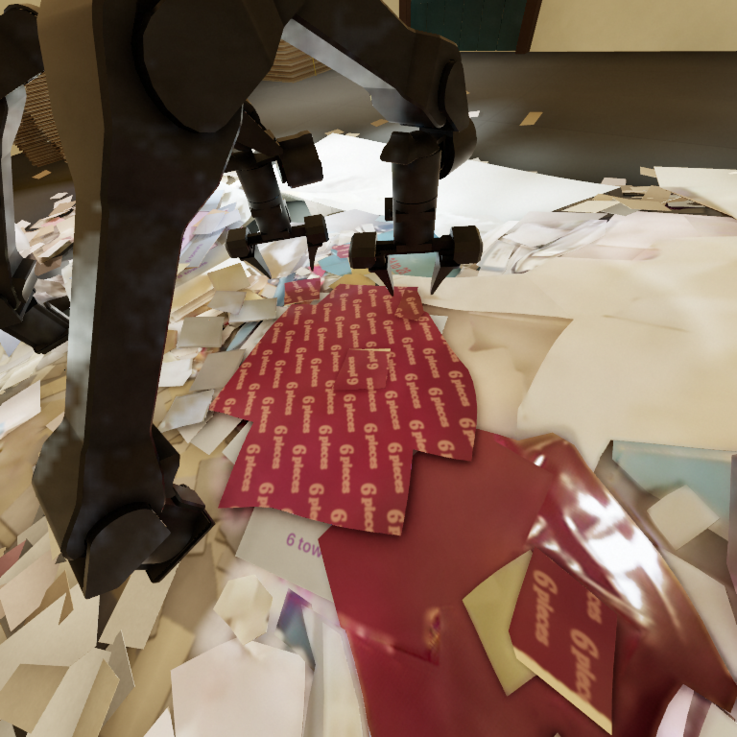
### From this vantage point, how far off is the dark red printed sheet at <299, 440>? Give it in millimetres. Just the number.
367

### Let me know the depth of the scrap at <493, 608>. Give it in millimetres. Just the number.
255

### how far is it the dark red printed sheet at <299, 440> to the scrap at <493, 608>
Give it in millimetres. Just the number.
267

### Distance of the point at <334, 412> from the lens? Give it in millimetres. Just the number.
388

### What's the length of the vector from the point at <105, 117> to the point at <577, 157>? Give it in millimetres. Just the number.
1353

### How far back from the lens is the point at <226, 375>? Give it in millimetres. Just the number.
468

